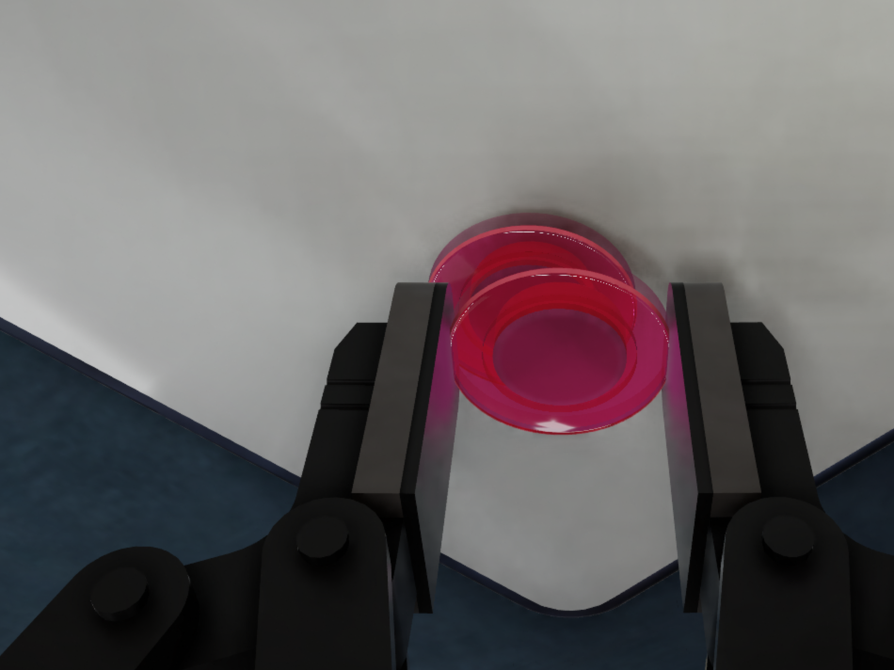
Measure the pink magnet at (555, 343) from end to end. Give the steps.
Physical size: about 2.9 cm
Edges: (450, 343), (668, 343)
Size in the image = 668 - 450 = 218 px
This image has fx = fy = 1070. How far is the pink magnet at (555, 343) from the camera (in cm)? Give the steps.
Depth = focal length * physical size / size in the image = 1070 * 2.9 / 218 = 14.2 cm
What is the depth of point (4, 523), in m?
0.20
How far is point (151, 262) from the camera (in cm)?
15.5
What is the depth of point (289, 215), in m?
0.15
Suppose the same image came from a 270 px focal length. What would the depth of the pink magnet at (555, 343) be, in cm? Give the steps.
Depth = focal length * physical size / size in the image = 270 * 2.9 / 218 = 3.6 cm
